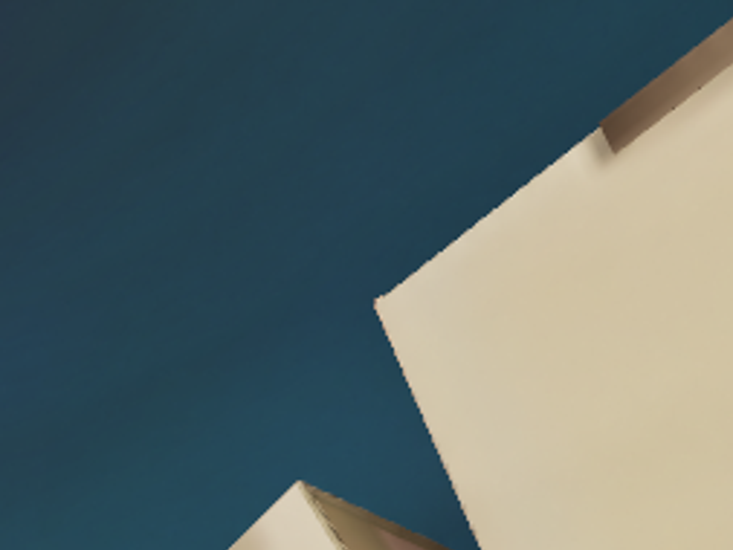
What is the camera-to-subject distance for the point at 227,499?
676mm

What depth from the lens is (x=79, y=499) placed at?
69.3 centimetres

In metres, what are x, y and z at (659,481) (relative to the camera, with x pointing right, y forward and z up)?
(0.035, 0.556, -0.025)

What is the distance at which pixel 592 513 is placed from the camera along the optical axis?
1.839 feet

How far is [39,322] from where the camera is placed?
2.327 ft

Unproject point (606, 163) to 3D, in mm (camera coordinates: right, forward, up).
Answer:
(30, 576, 14)

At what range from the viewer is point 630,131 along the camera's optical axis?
0.575 meters

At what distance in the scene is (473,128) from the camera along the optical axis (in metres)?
0.670

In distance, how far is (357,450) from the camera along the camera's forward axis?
66.4 cm

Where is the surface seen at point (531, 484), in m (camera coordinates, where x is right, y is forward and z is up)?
(0.020, 0.567, -0.025)

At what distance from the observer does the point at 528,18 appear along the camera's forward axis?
670 millimetres

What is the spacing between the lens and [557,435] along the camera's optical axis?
567 millimetres
